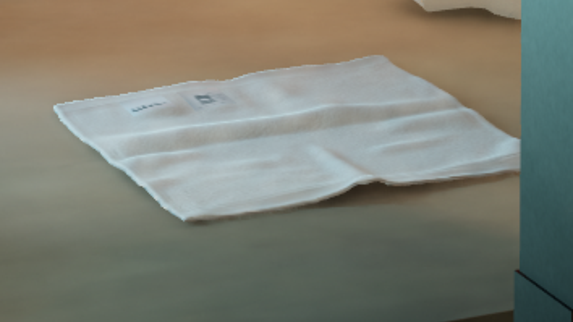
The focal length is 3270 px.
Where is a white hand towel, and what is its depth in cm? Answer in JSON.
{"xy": [195, 146], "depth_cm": 257.2}
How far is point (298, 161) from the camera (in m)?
2.533
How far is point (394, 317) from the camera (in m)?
2.229
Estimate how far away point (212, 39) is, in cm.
285.2
